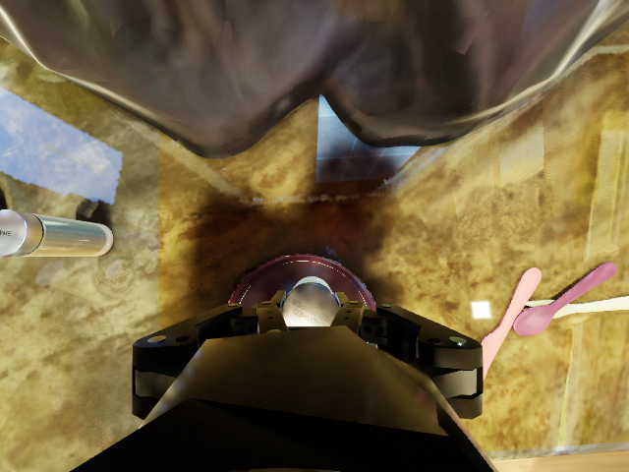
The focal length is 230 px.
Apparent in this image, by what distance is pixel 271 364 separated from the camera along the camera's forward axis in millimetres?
37

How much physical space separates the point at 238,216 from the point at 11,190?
0.307 m

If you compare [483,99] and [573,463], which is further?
[573,463]

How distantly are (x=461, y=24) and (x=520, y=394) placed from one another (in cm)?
43.0

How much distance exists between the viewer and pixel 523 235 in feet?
0.989

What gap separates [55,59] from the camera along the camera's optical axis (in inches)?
10.21

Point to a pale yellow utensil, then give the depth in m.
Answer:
(594, 306), 0.288 m

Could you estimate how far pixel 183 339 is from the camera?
0.309 ft

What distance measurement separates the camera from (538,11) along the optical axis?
219 mm

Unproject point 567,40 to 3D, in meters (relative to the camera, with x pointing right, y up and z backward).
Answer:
(0.266, 0.205, -0.238)

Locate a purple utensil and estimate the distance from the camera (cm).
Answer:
(532, 317), 28.3 cm

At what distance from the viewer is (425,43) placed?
0.241 m

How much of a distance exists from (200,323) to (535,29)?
0.383m

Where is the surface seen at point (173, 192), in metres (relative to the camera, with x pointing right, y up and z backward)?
(-0.189, 0.059, -0.304)

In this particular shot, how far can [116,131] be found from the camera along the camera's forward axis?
12.28 inches

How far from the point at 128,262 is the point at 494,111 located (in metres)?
0.519

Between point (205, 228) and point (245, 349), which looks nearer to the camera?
point (245, 349)

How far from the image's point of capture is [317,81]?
0.297m

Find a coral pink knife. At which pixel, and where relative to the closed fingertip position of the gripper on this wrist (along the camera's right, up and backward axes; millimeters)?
(519,300), offset (263, -25, -100)

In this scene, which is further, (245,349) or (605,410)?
(605,410)

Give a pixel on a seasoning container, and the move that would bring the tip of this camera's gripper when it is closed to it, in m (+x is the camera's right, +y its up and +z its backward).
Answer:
(70, 231), offset (-0.260, 0.061, -0.057)
